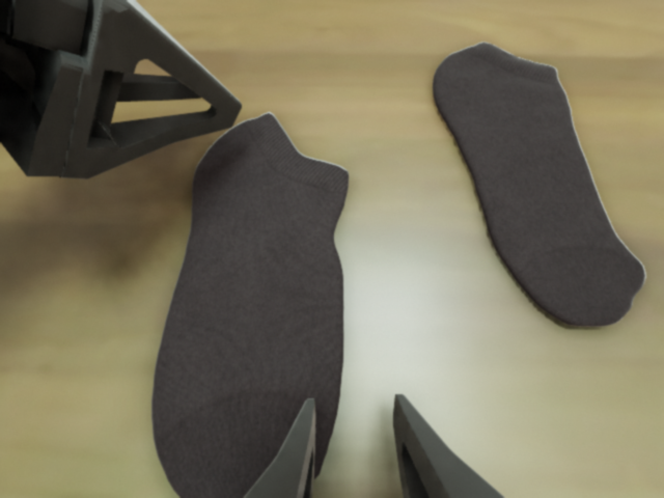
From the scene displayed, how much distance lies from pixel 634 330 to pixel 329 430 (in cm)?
15.1

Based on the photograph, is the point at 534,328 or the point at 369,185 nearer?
the point at 534,328

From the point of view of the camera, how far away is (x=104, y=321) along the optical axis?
154mm

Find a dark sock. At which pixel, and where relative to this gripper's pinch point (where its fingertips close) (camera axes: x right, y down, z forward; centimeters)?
[569,256], offset (11.2, -5.6, 4.2)

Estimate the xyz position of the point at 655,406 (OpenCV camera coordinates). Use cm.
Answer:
(14.1, 6.9, 13.8)

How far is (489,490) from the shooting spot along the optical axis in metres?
0.068

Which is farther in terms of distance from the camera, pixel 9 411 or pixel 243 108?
pixel 243 108

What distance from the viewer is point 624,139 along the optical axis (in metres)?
0.197

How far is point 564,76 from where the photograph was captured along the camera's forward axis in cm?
22.0

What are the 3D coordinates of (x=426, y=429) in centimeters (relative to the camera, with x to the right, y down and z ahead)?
(2.7, 5.2, 9.2)

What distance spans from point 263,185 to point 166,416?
0.120 m

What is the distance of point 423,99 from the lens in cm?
21.2

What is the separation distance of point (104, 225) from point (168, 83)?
3.33 inches

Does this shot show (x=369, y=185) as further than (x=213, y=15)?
No

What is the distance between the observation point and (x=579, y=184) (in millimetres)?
178

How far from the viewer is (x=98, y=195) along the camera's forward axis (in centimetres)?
18.3

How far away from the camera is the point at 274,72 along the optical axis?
8.78 inches

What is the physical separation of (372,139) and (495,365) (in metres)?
0.142
